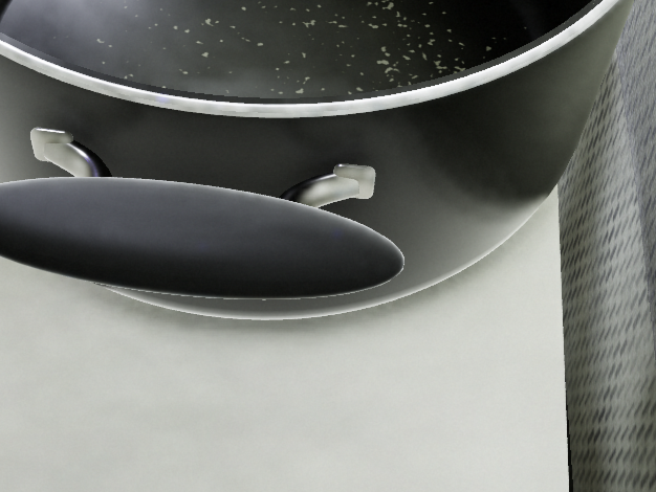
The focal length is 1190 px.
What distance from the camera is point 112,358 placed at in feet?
1.141

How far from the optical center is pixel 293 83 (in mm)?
410

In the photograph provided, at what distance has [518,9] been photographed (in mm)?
437

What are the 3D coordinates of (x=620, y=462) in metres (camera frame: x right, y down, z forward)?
(0.165, 0.122, 0.666)

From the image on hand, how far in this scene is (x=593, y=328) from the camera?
0.755 meters

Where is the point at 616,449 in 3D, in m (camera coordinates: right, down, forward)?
(0.165, 0.116, 0.677)

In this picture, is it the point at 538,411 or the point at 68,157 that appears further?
the point at 538,411

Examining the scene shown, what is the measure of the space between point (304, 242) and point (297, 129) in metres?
0.036

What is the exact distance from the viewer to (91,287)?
1.188ft

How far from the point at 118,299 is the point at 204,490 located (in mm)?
68

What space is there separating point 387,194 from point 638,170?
34.4cm

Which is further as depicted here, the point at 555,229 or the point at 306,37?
the point at 306,37

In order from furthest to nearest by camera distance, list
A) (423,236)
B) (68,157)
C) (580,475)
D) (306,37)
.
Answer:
(580,475) → (306,37) → (423,236) → (68,157)

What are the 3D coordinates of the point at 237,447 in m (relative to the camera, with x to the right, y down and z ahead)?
(-0.025, 0.056, 0.333)

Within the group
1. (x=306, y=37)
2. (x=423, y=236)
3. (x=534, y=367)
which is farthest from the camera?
(x=306, y=37)

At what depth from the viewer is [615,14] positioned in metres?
0.307

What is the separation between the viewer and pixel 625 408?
0.666 metres

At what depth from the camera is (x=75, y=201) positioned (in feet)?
0.833

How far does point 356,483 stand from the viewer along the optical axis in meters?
0.329

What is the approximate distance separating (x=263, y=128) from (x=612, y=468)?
47.3 centimetres

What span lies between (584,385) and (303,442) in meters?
0.468

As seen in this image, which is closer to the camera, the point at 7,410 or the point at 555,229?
the point at 7,410

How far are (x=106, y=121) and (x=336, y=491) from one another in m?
0.120
